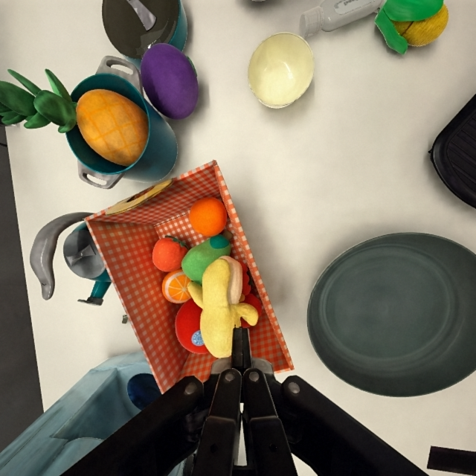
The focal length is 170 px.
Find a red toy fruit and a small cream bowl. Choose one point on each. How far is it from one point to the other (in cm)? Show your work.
Red toy fruit: at (168, 250), depth ≈ 24.9 cm
Small cream bowl: at (274, 72), depth ≈ 24.7 cm
Gap across the image ≈ 29.4 cm
Depth gap = 24.9 − 24.7 = 0.2 cm
Straight-line distance = √(gap across the image² + depth gap²) = √(29.4² + 0.2²) = 29.4 cm
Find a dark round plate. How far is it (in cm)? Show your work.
Pixel: (408, 294)
Opposite edges: (391, 233), (391, 396)
Span in the image = 396 − 233 = 163 px
Real span ≈ 25.1 cm
Depth = focal length × real span ÷ span in the image = 170 × 25.1 ÷ 163 = 26.2 cm
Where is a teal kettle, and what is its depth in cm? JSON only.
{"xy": [42, 256], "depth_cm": 19.4}
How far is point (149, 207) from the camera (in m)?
0.230
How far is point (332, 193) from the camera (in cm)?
26.7
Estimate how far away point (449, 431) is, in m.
0.300
